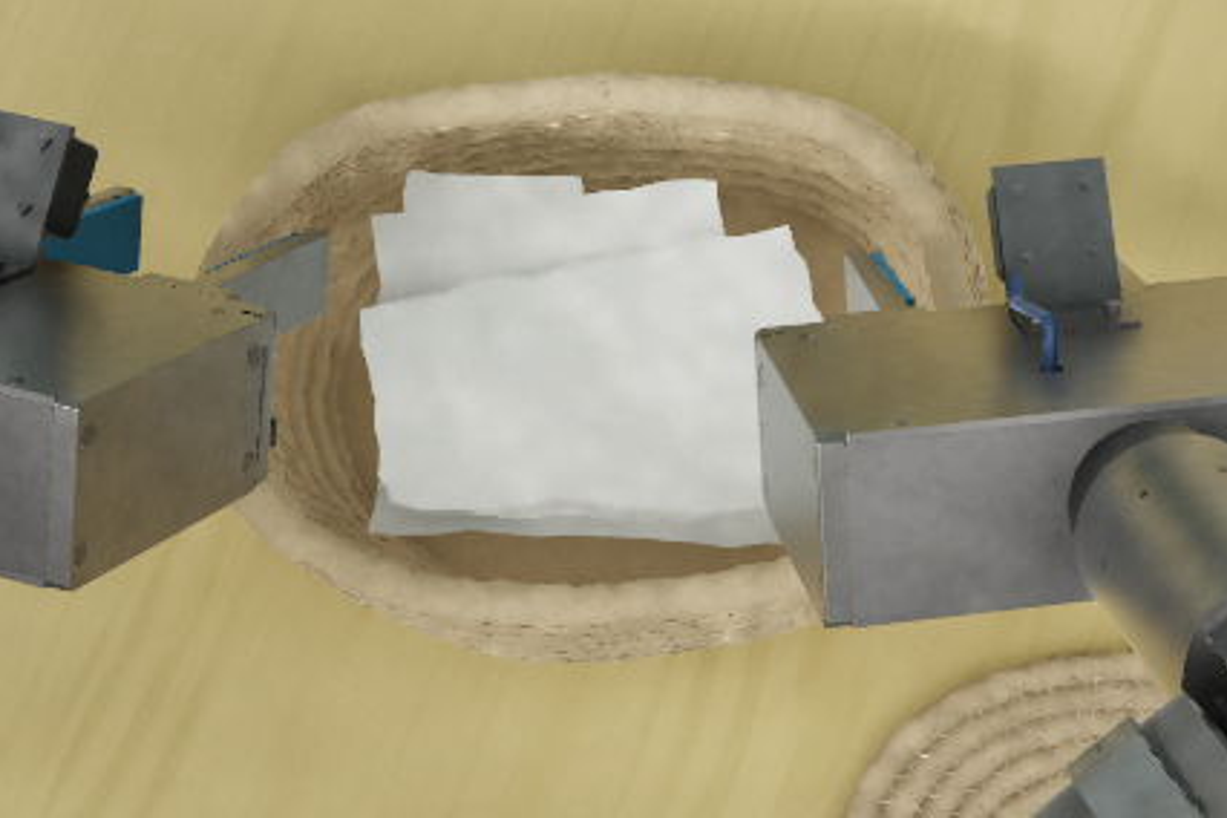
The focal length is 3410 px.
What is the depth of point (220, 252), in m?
0.904
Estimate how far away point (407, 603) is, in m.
0.883
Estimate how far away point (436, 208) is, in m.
0.929
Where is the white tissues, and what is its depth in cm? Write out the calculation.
Location: (519, 349)
Endpoints: (584, 535), (596, 193)
Apparent size = √((596 − 584)² + (535 − 193)²) = 342 px
Physical size ≈ 9.3 cm
Distance from the camera = focal length × physical size ÷ apparent size = 3410 × 9.3 ÷ 342 = 92.7 cm
